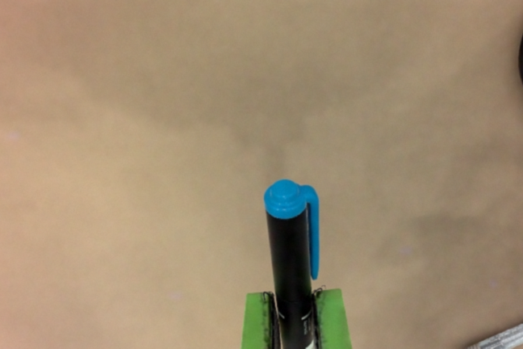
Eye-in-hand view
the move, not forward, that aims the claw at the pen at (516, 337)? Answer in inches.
right by 5.7, down by 4.4
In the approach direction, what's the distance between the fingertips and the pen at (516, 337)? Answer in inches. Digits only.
5.5
